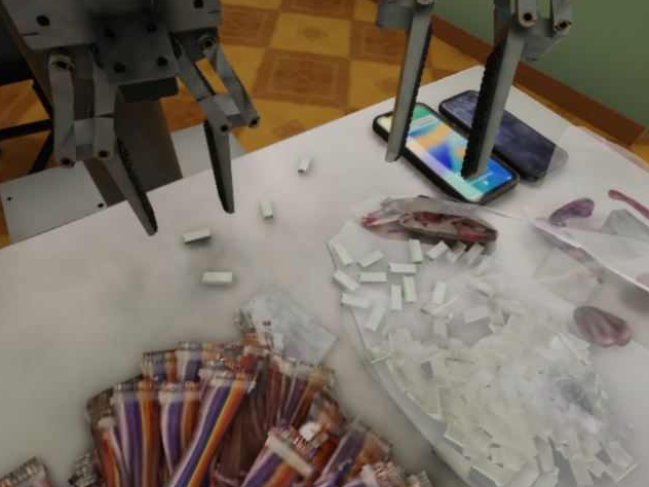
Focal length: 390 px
Operator: i need the depth for the multicoloured wire strip seen at [191, 477]
In centimeters, please.
Robot: 17.9 cm
Operator: Now find how far point [23, 233] is from the multicoloured wire strip seen at [191, 477]. In centimeters, please.
Robot: 87.4 cm
Operator: please estimate depth for point [112, 99]
In centimeters, please.
Robot: 18.9 cm
Operator: i need the depth for point [123, 362]
In centimeters, please.
Robot: 25.6 cm
Operator: From this vantage point, how far off is point [213, 138]? In centimeters, please.
Robot: 23.9 cm
Operator: I want to know how far point [123, 362] is from point [213, 138]. In centimeters, please.
Robot: 15.8 cm
Operator: Can you measure point [524, 0] to point [112, 99]? In centimeters, please.
Robot: 21.6 cm
Operator: Point [524, 0] and point [23, 233]: which one is nearer to the camera?
Robot: Point [524, 0]
